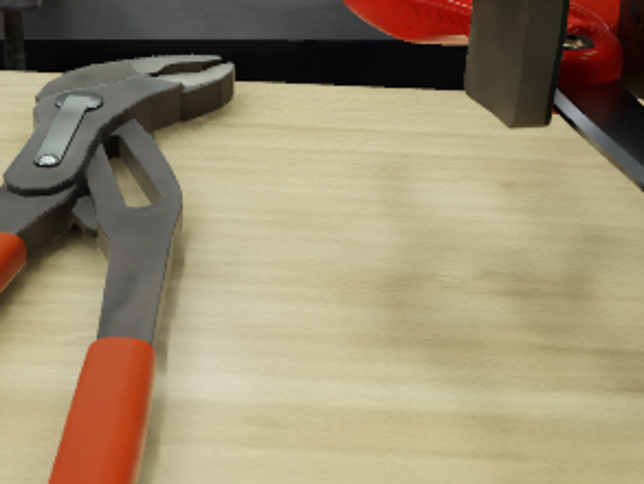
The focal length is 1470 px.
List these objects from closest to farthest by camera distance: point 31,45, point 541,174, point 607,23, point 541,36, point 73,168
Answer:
point 541,36
point 607,23
point 73,168
point 541,174
point 31,45

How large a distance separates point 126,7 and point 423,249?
0.772 feet

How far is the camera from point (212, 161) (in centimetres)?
34.2

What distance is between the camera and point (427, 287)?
29.1cm

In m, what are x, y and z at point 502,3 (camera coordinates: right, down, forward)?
(0.028, -0.037, 0.231)

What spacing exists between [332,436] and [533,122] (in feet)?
0.200

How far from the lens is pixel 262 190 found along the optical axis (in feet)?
1.078

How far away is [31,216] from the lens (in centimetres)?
29.1

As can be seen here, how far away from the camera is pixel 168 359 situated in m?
0.263

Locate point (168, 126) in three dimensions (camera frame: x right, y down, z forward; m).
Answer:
(-0.037, -0.028, 0.357)

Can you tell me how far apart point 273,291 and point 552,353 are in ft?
0.182

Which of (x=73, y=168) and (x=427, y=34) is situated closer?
(x=427, y=34)

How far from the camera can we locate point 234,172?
1.104ft

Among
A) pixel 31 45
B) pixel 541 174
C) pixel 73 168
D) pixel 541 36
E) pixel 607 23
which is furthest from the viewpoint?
pixel 31 45

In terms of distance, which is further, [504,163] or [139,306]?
[504,163]

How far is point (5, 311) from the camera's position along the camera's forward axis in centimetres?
27.6

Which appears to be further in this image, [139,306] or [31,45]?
[31,45]

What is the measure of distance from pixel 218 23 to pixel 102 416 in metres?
0.289

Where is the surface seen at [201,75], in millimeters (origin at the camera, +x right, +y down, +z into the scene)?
(-30, -41, 366)

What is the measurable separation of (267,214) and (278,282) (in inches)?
1.21

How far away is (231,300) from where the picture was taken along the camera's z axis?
11.15 inches

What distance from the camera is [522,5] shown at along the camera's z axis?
225mm
